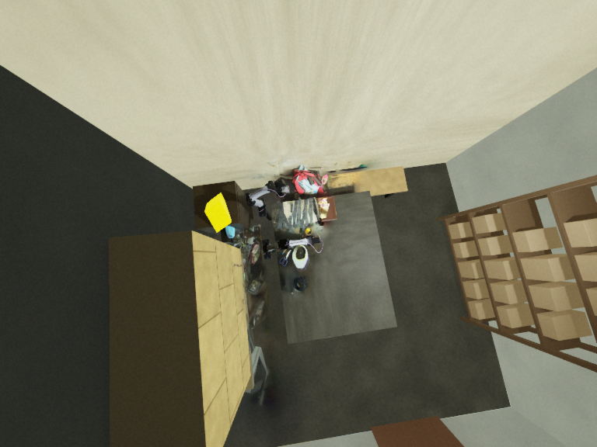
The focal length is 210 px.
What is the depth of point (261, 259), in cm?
277.0
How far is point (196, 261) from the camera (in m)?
1.359
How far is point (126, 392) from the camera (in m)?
1.217
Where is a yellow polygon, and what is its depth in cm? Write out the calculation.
Pixel: (218, 207)
Endpoints: (211, 199), (226, 225)
Apparent size = sqrt((226 - 211)**2 + (225 - 199)**2) = 30 px
Physical size ~ 31.5 cm
Distance = focal length * physical size / apparent size = 210 * 31.5 / 30 = 220.5 cm
